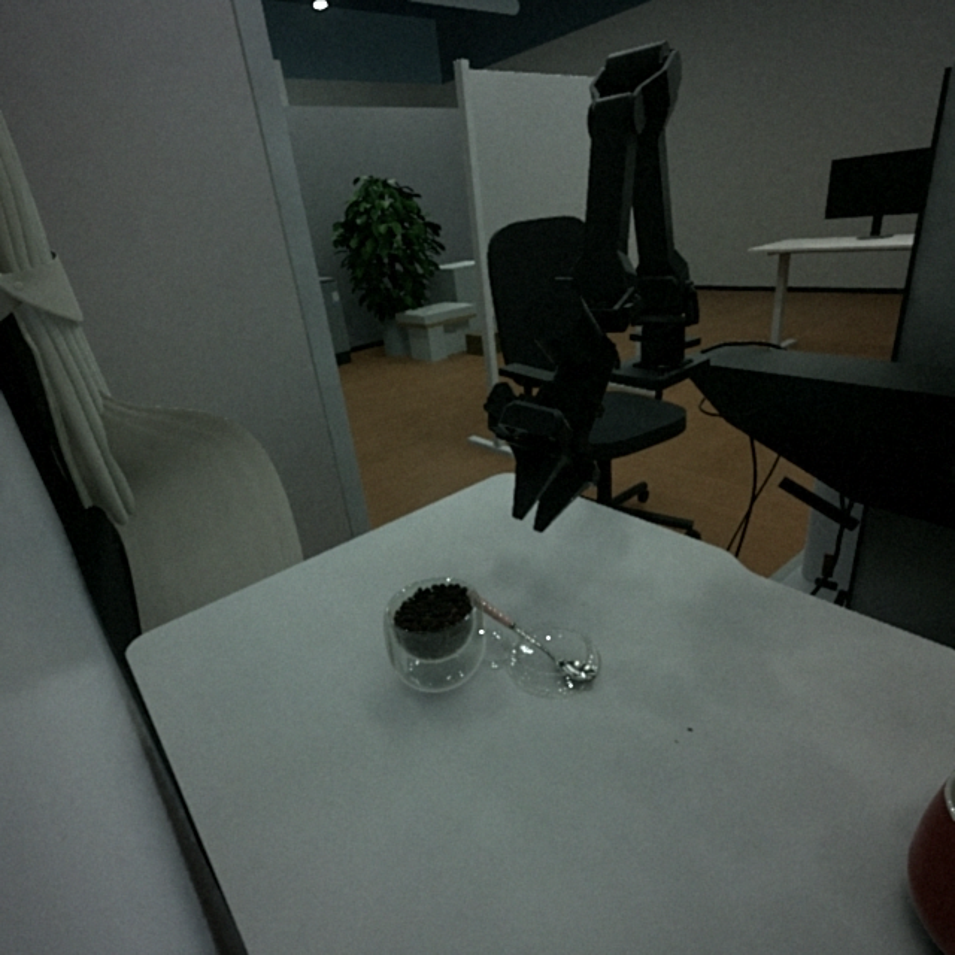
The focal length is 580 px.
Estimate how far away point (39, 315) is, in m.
0.984
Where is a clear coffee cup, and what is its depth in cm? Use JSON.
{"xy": [418, 669], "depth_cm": 51.4}
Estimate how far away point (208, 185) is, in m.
1.434
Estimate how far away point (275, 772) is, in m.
0.486
